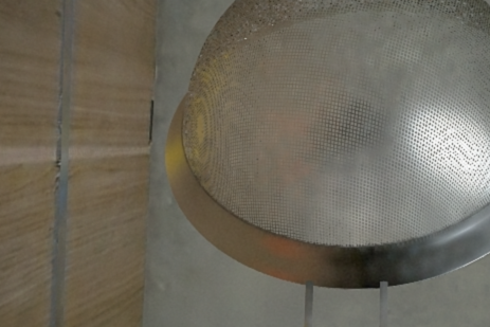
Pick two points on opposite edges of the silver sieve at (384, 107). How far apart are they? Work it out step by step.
True size ≈ 10.7 cm
Opposite edges: (236, 260), (487, 3)
Size in the image = √((487 − 236)² + (260 − 3)²) = 359 px
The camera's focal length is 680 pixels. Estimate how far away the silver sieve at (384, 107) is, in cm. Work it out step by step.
Depth = focal length × true size ÷ size in the image = 680 × 10.7 ÷ 359 = 20.3 cm
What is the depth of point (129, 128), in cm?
68.2
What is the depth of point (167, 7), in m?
0.756
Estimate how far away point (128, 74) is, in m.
0.671
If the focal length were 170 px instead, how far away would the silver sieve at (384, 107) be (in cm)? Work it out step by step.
Depth = focal length × true size ÷ size in the image = 170 × 10.7 ÷ 359 = 5.1 cm
